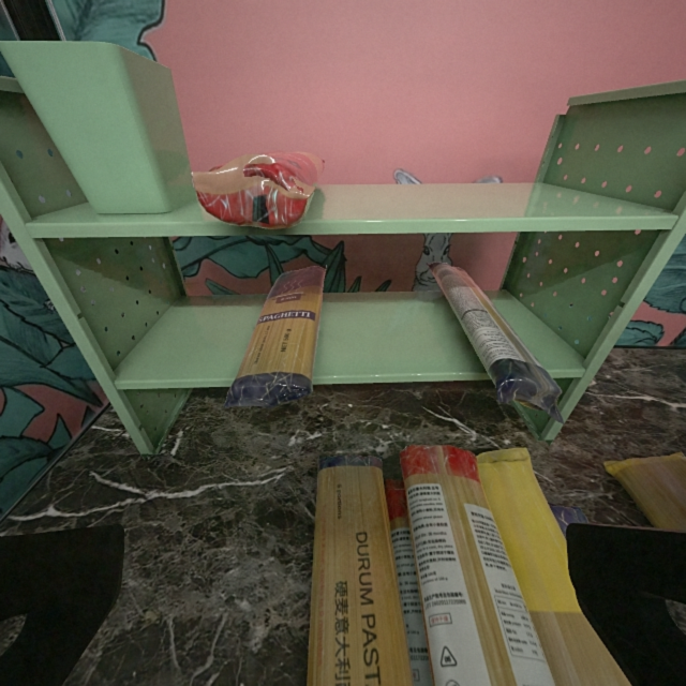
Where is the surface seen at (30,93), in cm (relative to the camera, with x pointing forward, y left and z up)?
(19.0, 19.5, 15.6)

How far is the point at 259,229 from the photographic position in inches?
8.77

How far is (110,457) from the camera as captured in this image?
375mm

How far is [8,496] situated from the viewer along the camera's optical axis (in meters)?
0.370

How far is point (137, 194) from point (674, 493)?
1.823 ft

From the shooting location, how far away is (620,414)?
0.429 m

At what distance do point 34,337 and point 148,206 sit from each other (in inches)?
12.26

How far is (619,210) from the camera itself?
24.5 centimetres

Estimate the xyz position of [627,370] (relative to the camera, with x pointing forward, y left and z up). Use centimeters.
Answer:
(50.6, -47.3, -4.5)

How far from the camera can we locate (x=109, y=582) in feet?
0.198

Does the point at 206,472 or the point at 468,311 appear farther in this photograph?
the point at 206,472

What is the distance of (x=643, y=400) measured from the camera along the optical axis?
45.0cm

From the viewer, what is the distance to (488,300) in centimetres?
36.5

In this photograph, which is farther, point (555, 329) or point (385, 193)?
point (555, 329)

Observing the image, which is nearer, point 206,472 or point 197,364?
point 197,364

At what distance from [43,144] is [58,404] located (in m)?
0.348

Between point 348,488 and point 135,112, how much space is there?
0.351m
